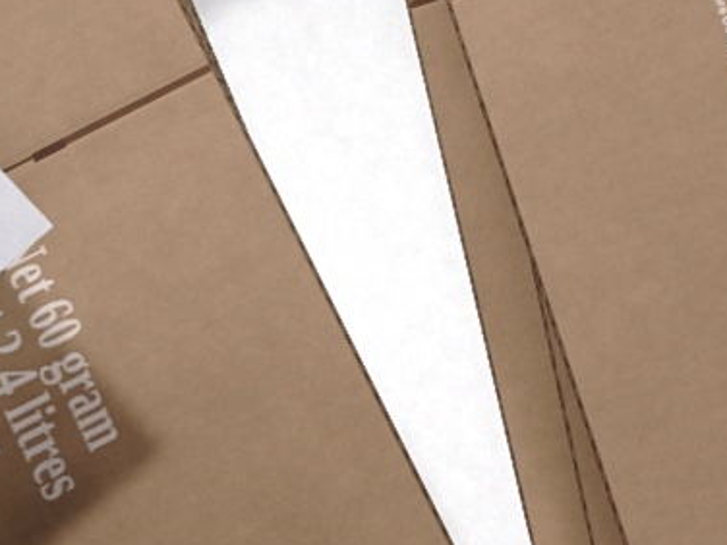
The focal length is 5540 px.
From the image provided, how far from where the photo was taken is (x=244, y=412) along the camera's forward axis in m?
1.474

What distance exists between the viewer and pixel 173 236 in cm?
150.1

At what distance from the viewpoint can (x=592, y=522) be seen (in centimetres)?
146.7

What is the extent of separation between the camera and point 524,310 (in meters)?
1.511

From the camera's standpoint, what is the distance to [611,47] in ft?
4.964

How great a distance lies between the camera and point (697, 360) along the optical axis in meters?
1.468

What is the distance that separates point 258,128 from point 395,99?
0.041 m

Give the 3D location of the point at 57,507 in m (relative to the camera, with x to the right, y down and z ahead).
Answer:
(-0.082, 0.063, 1.475)

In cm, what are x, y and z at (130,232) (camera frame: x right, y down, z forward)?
(-6.3, -1.1, 150.5)

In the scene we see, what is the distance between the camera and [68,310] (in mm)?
1499

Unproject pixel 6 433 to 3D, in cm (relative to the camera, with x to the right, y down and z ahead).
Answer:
(-9.6, 4.3, 148.7)

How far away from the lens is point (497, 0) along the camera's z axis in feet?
5.007

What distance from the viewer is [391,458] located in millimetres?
1459
